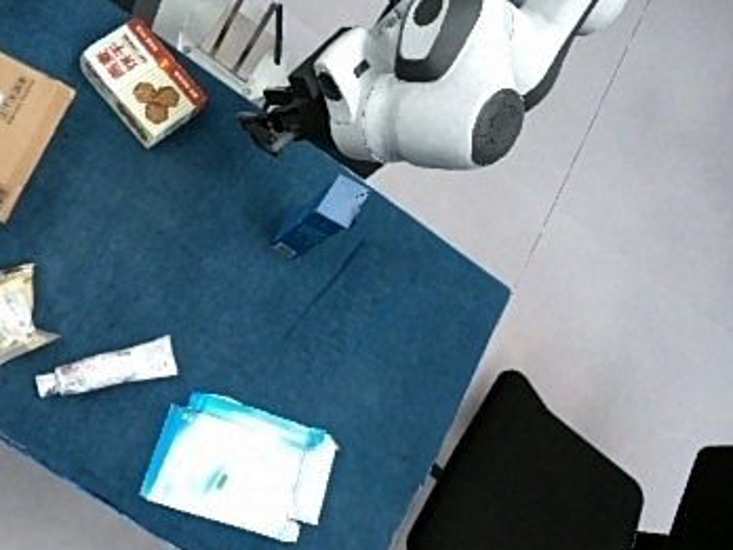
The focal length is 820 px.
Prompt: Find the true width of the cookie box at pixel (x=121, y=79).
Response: Close to 4 inches.

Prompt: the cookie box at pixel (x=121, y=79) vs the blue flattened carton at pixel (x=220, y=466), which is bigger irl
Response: bigger is the blue flattened carton

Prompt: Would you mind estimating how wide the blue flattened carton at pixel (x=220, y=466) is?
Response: Around 6 inches across.

